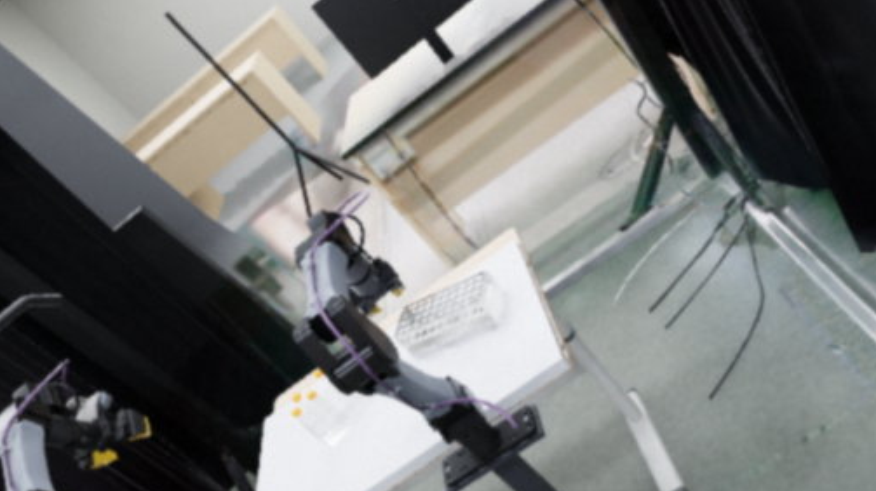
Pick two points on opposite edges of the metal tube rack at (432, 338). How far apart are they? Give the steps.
Physical span ≈ 27.3 cm
Edges: (393, 338), (506, 290)
Span in pixels = √((506 - 393)² + (338 - 290)²) = 123 px
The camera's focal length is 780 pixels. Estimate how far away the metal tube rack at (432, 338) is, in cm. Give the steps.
Distance = focal length · physical span / span in pixels = 780 · 27.3 / 123 = 173.1 cm
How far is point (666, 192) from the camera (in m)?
2.89
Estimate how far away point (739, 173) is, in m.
2.45
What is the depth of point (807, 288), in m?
2.16
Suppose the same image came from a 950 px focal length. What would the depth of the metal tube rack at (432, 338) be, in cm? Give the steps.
Distance = focal length · physical span / span in pixels = 950 · 27.3 / 123 = 210.9 cm
